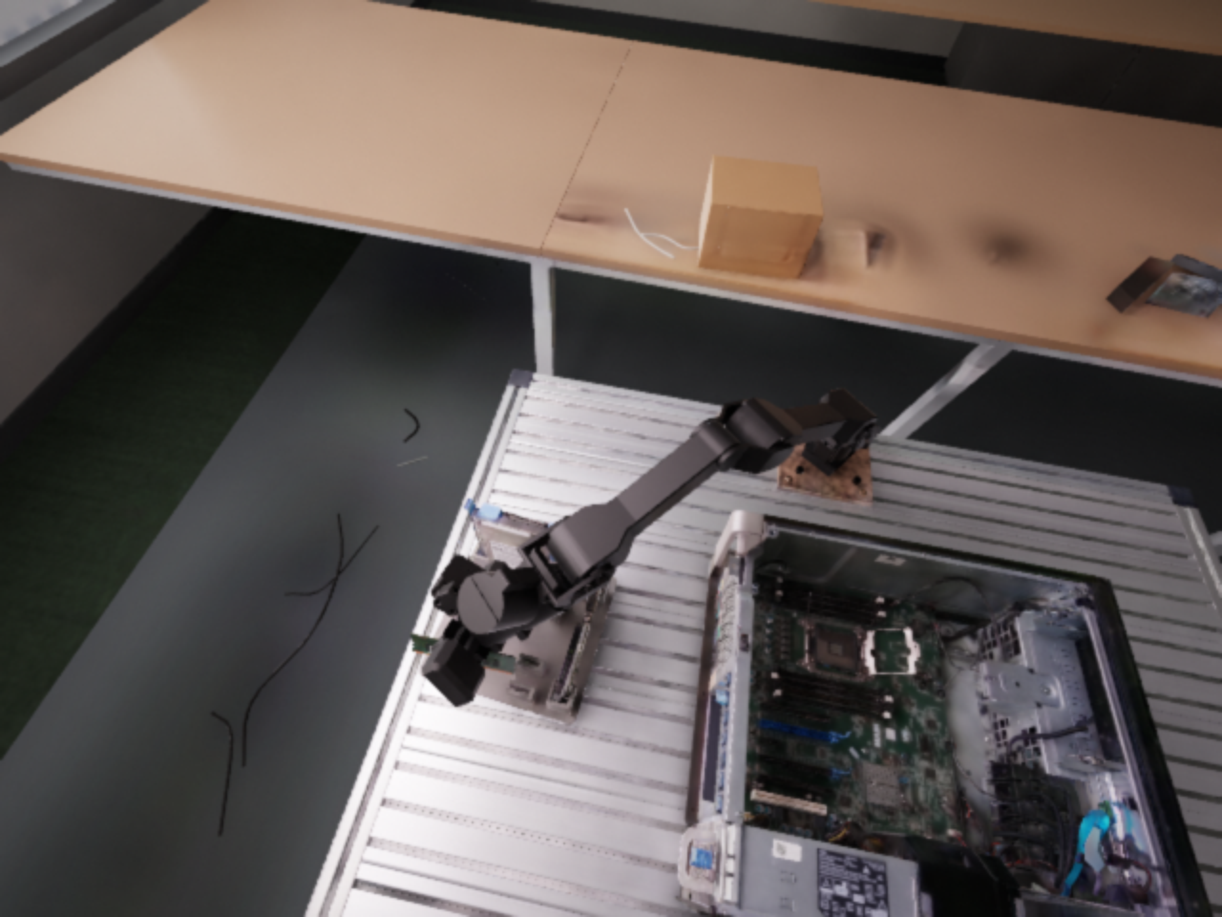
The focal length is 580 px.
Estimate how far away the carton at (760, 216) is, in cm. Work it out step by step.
Real span ≈ 25.7 cm
Edge pixels: (702, 210), (820, 224)
Span in pixels = √((820 - 702)² + (224 - 210)²) = 119 px
Distance = focal length · real span / span in pixels = 580 · 25.7 / 119 = 125.3 cm
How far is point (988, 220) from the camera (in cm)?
155.2
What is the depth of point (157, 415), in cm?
198.8
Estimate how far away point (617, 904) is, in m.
0.653
